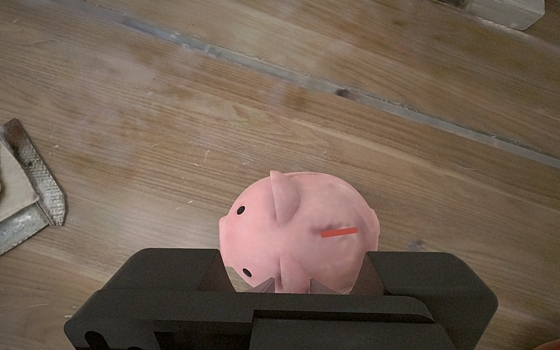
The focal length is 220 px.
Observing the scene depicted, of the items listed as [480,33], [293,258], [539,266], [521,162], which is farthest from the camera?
[480,33]

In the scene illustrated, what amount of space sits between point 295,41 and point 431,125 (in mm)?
269

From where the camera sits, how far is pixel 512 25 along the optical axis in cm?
46.4

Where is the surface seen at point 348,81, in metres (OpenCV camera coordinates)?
(0.115, -0.156, 0.358)

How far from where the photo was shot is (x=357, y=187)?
324 mm

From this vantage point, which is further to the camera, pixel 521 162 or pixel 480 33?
pixel 480 33

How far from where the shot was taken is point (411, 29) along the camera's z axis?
393 mm

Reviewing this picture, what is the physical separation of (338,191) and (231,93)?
24.3 centimetres

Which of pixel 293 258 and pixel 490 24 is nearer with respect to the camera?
pixel 293 258

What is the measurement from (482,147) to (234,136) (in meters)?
0.410

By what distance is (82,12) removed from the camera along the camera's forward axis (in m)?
0.337

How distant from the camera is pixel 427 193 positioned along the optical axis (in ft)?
1.091

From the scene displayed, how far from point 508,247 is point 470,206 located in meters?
0.081

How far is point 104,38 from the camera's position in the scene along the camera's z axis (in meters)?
0.332

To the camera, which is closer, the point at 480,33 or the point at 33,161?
the point at 33,161

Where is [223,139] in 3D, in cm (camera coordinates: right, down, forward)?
(-8.3, -5.2, 31.9)

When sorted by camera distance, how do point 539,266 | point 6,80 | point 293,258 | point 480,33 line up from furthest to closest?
point 480,33, point 539,266, point 6,80, point 293,258

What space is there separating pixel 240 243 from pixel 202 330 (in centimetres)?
13.3

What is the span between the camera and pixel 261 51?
354 mm

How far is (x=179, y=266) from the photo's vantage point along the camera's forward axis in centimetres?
4.4

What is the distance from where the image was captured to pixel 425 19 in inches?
15.78

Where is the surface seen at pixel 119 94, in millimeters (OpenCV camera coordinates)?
(-235, -119, 317)

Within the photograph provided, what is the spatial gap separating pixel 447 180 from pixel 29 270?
585mm
